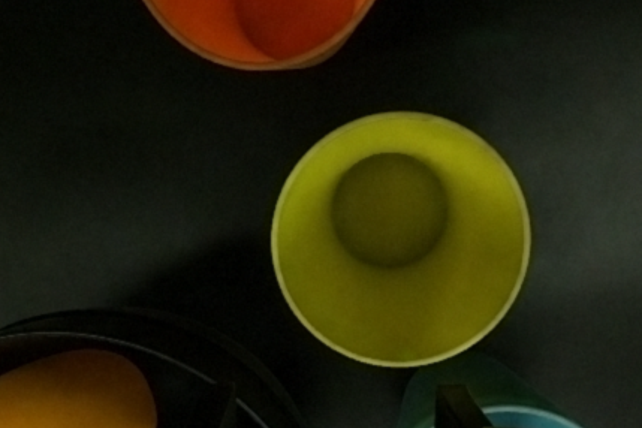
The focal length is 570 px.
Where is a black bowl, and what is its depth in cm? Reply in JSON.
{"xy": [210, 340], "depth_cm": 20.5}
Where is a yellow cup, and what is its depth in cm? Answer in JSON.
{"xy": [397, 247], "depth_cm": 25.3}
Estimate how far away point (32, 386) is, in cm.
19.7
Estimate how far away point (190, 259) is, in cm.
26.6
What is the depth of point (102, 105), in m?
0.255
